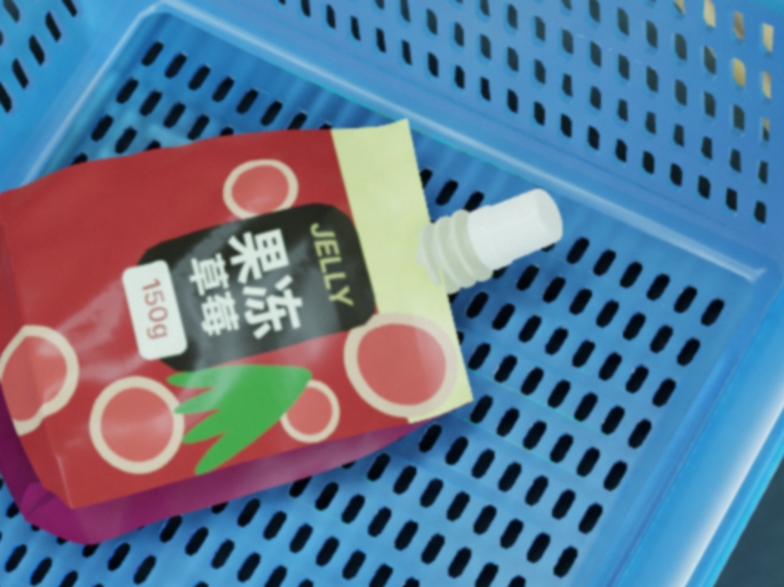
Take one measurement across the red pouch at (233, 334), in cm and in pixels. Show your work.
True span ≈ 8.7 cm
Endpoints: (174, 147), (280, 484)
Span in pixels = sqrt((280 - 174)^2 + (484 - 147)^2) = 353 px
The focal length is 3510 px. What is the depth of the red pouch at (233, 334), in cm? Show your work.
Distance from the camera = focal length * true span / span in pixels = 3510 * 8.7 / 353 = 86.5 cm
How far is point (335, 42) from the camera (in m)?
0.891
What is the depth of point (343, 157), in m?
0.861
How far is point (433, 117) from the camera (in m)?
0.883
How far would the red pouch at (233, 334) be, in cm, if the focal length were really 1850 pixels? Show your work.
Distance from the camera = focal length * true span / span in pixels = 1850 * 8.7 / 353 = 45.6 cm
